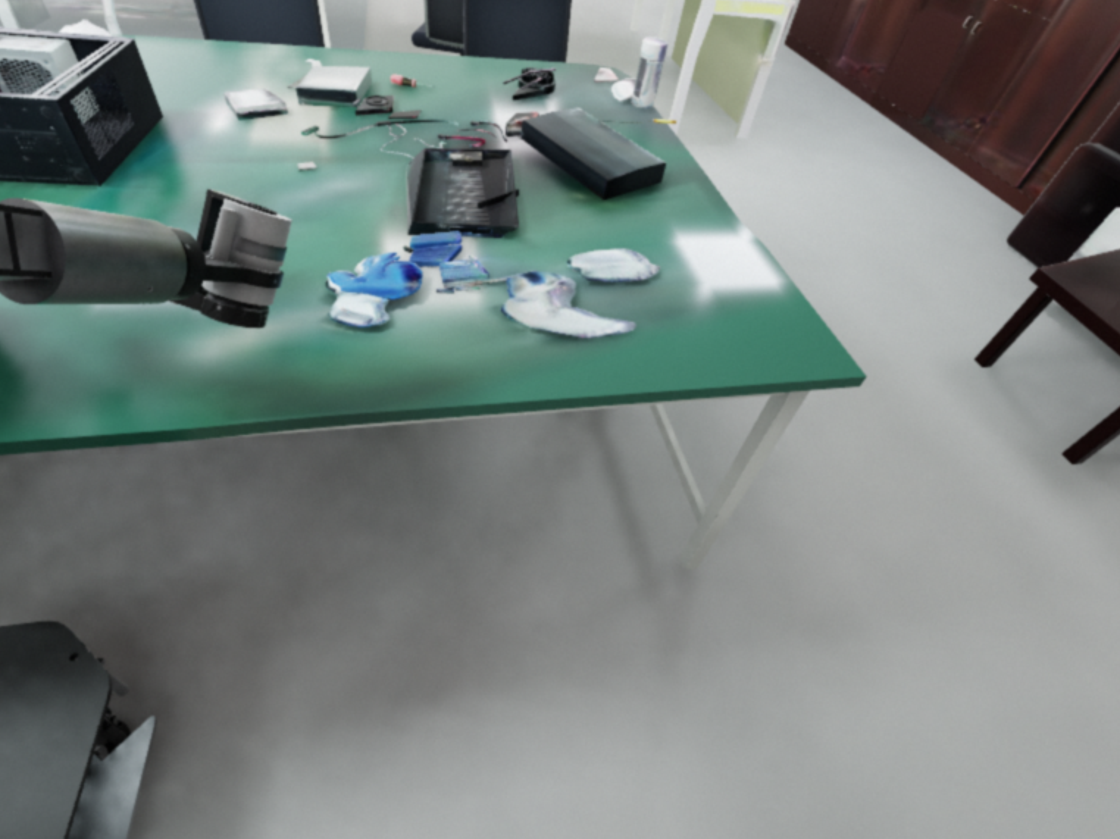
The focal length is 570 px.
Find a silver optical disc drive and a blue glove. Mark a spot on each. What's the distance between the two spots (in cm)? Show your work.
Silver optical disc drive: pixel (335, 93), depth ≈ 151.3 cm
Blue glove: pixel (403, 279), depth ≈ 101.5 cm
Offset across the image ≈ 66.4 cm
Depth offset = 151.3 − 101.5 = 49.8 cm
Total distance = √(offset across the image² + depth offset²) = √(66.4² + 49.8²) = 83.0 cm
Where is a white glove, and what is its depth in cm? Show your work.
Pixel: (623, 263)
Edge pixels: (567, 265), (655, 265)
Size in pixels = 655 − 567 = 88 px
True size ≈ 17.9 cm
Distance = focal length × true size ÷ size in pixels = 570 × 17.9 ÷ 88 = 115.9 cm
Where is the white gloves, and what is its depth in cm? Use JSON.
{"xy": [550, 304], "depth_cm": 100.7}
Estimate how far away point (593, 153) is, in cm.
137.9
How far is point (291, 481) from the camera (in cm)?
159.6
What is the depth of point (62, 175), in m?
1.137
